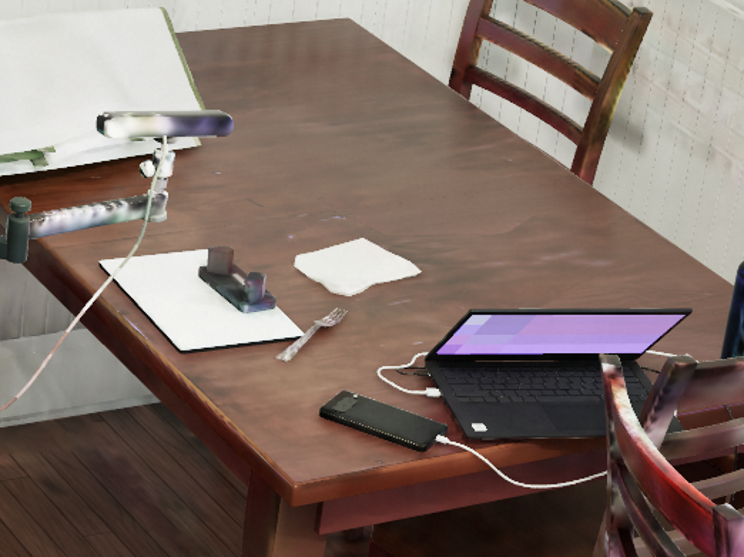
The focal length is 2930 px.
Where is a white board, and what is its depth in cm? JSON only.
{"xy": [210, 292], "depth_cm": 434.1}
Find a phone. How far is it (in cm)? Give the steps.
Pixel: (372, 412)
Edges: (328, 401), (435, 439)
Apparent size = √((435 - 328)² + (439 - 401)²) = 114 px
Physical size ≈ 16.5 cm
Distance = focal length × physical size / apparent size = 2930 × 16.5 / 114 = 424.1 cm
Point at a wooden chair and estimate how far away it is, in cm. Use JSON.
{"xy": [633, 467], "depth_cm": 374.3}
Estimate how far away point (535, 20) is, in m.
5.737
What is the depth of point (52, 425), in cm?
552.1
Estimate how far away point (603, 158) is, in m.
5.856
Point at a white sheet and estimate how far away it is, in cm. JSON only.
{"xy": [352, 278], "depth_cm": 444.2}
